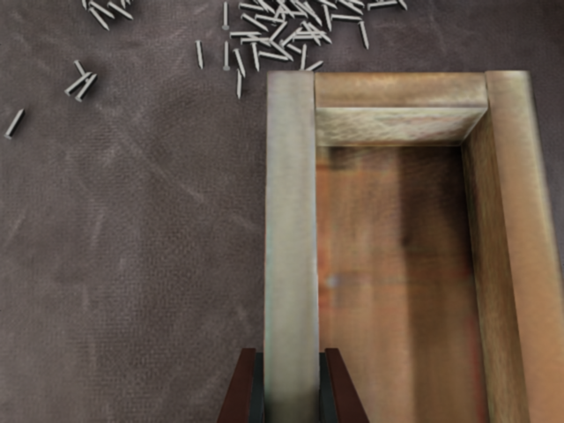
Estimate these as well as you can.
### Which one is more distant from the lens: point 202,315 or point 252,422?
Point 202,315

### Range to point 224,110 in centimetres?
23.0 cm

### Need depth of point 37,191 from the camera. Answer in centimetres.
21.9 cm

### Please tell me the depth of point 204,69 as seen from the camera. Answer in centimetres.
23.7 cm

### What is the distance between the camera and point 550,209 in centimetres?
15.4 cm

### If you measured straight from point 37,191 to point 224,110 with a ruler, what would you get in centimetres?
8.3 cm

